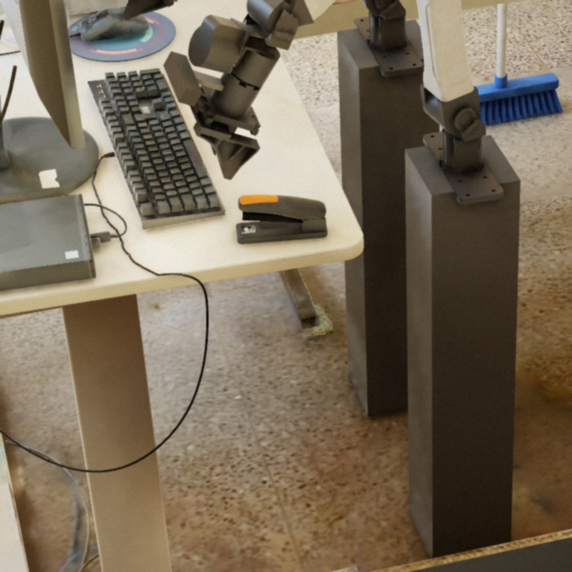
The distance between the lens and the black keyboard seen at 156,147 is 3.12 meters.
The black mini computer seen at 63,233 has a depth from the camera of 2.92 meters.
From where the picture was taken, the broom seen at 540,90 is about 4.59 meters away.
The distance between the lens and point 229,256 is 2.91 meters.
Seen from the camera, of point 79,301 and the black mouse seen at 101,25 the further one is the black mouse seen at 101,25.
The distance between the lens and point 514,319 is 3.20 meters.
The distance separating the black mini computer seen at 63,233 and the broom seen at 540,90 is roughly 1.93 meters.
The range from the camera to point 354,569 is 3.40 meters.
